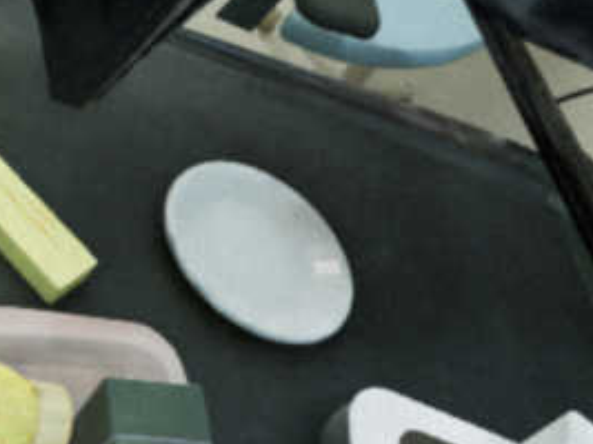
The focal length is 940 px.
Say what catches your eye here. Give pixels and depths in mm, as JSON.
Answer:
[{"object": "white round plate", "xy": [247, 227], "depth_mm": 455}, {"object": "yellow block", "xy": [54, 245], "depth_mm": 368}]

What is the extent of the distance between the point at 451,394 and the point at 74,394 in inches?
7.83

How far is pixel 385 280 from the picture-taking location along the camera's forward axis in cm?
49.6

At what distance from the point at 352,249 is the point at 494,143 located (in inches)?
8.25

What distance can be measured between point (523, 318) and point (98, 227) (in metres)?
0.255

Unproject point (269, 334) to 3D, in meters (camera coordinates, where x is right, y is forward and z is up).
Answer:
(-0.012, 0.408, -0.047)

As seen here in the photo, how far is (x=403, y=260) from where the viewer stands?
516 mm

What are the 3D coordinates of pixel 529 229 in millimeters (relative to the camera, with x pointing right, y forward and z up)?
(141, 612, -3)

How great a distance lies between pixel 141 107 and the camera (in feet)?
1.546

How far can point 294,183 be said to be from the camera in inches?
19.88

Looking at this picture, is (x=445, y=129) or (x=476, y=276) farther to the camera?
(x=445, y=129)

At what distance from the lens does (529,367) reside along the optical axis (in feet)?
1.704

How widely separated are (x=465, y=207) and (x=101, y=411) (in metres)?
0.332

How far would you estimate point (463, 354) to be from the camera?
49.4cm

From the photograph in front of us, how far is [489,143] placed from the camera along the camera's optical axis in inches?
26.02

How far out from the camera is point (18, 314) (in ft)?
1.105
